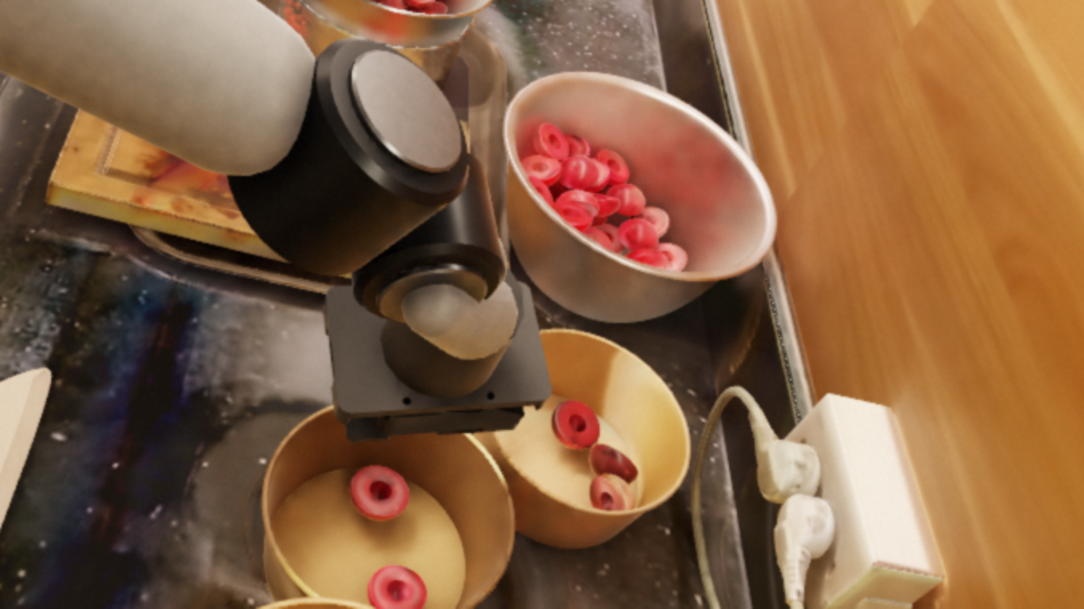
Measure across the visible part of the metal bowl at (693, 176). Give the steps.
Actual size ≈ 21.2 cm
Edge pixels: (505, 201), (770, 190)
Size in the image = √((770 − 505)² + (201 − 190)²) = 265 px
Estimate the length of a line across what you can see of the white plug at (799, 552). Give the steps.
Actual size ≈ 5.8 cm
Edge pixels: (790, 602), (811, 497)
Size in the image = √((811 − 790)² + (602 − 497)²) = 107 px
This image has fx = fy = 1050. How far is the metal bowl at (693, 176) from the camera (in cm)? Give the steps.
Depth = focal length × actual size / size in the image = 1050 × 21.2 / 265 = 84.0 cm
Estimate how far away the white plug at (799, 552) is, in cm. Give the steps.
Depth = focal length × actual size / size in the image = 1050 × 5.8 / 107 = 56.9 cm
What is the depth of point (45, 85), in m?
0.294
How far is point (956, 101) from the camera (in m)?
0.640
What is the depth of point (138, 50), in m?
0.288
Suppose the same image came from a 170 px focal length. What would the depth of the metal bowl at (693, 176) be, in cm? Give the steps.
Depth = focal length × actual size / size in the image = 170 × 21.2 / 265 = 13.6 cm
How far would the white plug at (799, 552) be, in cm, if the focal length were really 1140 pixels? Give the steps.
Depth = focal length × actual size / size in the image = 1140 × 5.8 / 107 = 61.8 cm
